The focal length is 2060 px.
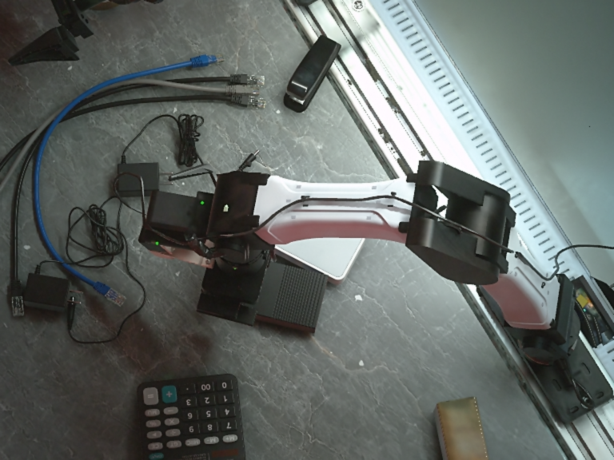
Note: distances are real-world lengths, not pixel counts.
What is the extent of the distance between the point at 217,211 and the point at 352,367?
369mm

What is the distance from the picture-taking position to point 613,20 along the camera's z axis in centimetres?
256.8

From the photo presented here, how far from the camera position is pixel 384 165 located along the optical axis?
99.63 inches

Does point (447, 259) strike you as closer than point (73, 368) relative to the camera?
Yes

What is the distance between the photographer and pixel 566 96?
2.537 m

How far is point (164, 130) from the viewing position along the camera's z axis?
2.511 m

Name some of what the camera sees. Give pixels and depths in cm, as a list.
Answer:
- black ethernet cable (14, 297): 243.3 cm
- gray ethernet cable (253, 90): 252.0 cm
- black stapler (301, 79): 248.8 cm
- blue ethernet cable (203, 61): 252.2 cm

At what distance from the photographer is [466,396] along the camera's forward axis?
2.427m

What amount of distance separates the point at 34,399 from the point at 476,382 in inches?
20.46

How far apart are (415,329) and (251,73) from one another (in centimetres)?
37.9

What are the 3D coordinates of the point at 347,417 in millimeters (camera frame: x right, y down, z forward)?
(47, 220, 2415)

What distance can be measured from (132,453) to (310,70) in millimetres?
508

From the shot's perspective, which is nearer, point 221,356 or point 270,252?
point 270,252

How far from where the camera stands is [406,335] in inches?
96.29

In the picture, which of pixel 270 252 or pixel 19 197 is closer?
pixel 270 252

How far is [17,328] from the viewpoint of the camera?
243.3 centimetres

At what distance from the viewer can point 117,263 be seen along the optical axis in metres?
2.460

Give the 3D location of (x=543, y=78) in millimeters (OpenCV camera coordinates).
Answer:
(292, -187, 2542)
